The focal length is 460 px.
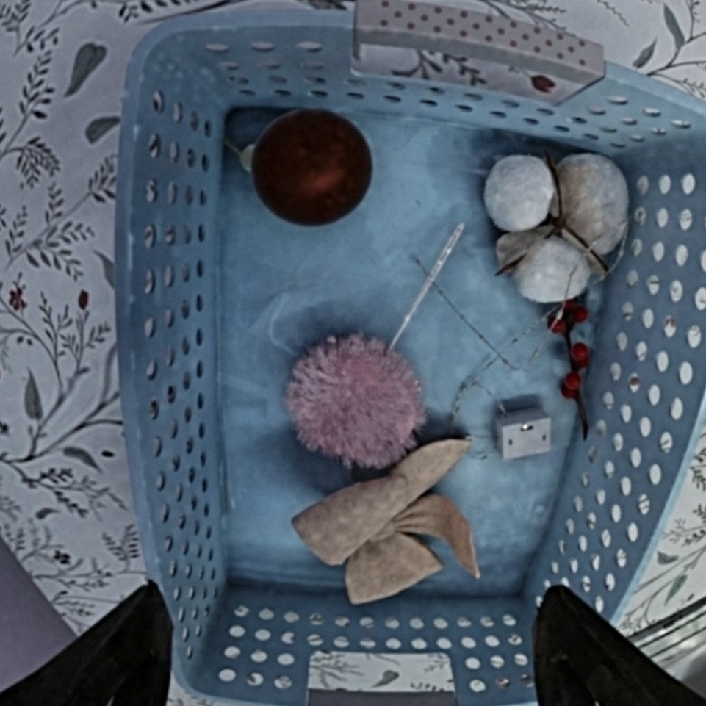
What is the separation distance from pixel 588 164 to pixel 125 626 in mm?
215

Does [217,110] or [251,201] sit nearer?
[217,110]

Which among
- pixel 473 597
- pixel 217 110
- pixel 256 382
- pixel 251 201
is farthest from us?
pixel 473 597

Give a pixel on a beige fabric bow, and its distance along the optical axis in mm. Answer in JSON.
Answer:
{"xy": [372, 505], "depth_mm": 189}

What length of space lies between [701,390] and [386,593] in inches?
7.19

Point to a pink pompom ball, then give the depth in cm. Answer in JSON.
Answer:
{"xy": [333, 408], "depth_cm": 18.3}

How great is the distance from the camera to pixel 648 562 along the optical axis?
6.19 inches

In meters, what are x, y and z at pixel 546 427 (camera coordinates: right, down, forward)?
(0.096, 0.036, 0.214)

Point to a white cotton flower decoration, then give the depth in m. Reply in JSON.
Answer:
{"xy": [547, 202], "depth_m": 0.172}

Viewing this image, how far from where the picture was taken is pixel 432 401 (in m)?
0.23

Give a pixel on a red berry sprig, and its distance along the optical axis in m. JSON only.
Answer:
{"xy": [579, 356], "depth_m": 0.198}

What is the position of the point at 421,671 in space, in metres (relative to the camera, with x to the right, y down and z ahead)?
(0.053, 0.237, 0.286)

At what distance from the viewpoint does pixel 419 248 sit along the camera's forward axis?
0.672 ft

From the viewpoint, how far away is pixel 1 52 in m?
0.17

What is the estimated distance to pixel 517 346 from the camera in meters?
0.22

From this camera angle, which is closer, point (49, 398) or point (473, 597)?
point (49, 398)

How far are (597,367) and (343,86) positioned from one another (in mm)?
176

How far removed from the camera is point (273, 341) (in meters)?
0.22

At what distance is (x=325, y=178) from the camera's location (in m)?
0.15

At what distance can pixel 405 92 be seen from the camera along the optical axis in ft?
0.52

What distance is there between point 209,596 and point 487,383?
186 mm
